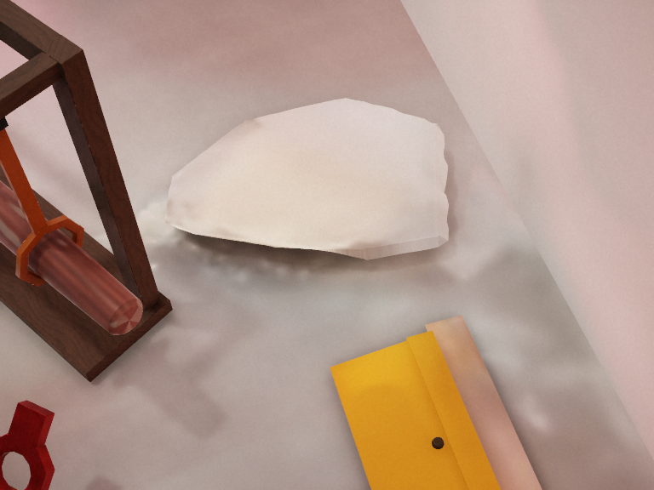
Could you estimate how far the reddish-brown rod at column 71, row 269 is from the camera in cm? Around 55.7 centimetres
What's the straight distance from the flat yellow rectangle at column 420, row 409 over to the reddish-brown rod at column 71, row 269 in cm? Around 27.7 centimetres
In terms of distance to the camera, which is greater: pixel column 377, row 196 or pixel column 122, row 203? Pixel column 377, row 196
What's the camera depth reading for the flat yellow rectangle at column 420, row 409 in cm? Around 65.5 centimetres
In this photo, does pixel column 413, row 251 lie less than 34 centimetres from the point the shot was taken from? No
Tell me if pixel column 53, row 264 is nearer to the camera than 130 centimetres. Yes
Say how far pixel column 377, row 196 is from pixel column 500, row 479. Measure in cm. Around 24.9 centimetres
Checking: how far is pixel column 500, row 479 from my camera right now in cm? Around 62.4 centimetres
